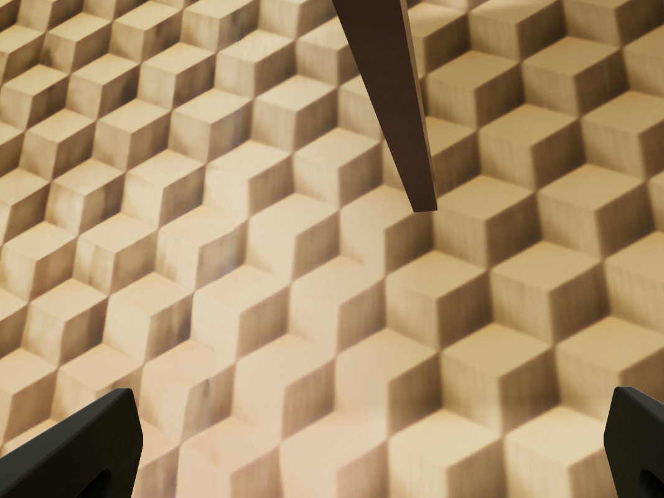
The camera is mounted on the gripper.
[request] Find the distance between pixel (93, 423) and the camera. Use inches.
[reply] 3.9in
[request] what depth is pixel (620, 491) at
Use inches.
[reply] 4.3in
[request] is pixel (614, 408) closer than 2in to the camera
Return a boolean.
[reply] false
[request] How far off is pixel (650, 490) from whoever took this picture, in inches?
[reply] 4.0in
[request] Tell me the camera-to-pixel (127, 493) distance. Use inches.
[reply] 4.5in
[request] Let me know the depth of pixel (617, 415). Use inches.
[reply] 4.4in
